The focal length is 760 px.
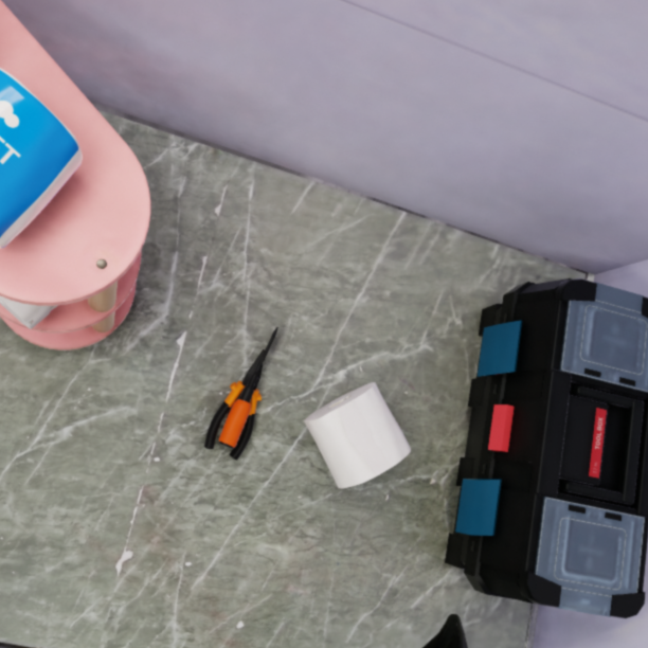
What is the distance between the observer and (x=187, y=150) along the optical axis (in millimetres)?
1069

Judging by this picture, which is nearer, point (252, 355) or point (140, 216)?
point (140, 216)

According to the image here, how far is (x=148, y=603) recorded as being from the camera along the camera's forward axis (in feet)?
3.165

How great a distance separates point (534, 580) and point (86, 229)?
0.644m

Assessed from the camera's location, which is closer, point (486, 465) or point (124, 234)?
point (124, 234)

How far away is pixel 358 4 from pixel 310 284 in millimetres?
450

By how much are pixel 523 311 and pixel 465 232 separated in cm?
21.8

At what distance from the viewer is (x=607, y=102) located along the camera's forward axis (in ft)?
2.555

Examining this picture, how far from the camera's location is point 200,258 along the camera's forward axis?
1051mm

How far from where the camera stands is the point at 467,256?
117.1 cm

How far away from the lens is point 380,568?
3.474 ft

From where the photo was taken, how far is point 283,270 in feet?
3.553

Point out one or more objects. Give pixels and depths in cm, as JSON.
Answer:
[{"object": "long nosed pliers", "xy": [229, 402], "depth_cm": 101.6}, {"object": "white paper towel roll", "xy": [359, 430], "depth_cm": 96.7}, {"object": "black toolbox", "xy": [549, 528], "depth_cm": 91.4}]

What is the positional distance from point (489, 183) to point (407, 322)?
0.775ft

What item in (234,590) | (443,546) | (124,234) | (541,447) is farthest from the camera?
(443,546)

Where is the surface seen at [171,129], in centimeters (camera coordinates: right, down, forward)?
(-22.0, -27.9, 108.1)

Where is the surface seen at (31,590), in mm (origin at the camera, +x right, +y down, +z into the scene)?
(-362, 329, 928)

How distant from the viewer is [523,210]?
3.525 ft
